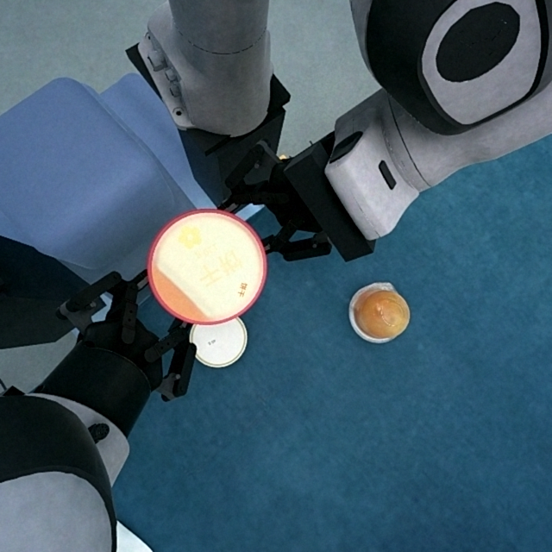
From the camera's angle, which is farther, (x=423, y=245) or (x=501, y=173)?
(x=501, y=173)

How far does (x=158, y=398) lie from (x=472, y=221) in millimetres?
568

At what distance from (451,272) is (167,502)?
1.773 ft

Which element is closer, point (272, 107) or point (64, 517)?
point (64, 517)

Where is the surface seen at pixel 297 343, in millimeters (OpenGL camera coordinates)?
(33, -101, -471)

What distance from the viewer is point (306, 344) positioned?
472mm

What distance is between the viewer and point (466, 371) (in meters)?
0.494

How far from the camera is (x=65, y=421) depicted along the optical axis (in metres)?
0.103

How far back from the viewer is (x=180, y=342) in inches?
13.29

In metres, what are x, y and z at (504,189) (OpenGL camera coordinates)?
(0.395, 0.150, -0.545)

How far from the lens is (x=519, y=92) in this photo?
162mm

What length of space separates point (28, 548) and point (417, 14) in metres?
0.220

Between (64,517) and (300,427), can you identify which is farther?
(300,427)

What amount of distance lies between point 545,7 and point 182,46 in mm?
368

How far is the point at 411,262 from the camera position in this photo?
50.8cm

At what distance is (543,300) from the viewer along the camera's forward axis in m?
0.526

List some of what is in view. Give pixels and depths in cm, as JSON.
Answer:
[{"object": "small orange snack cup", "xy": [379, 319], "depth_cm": 43.6}]

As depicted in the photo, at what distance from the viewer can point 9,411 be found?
0.290ft
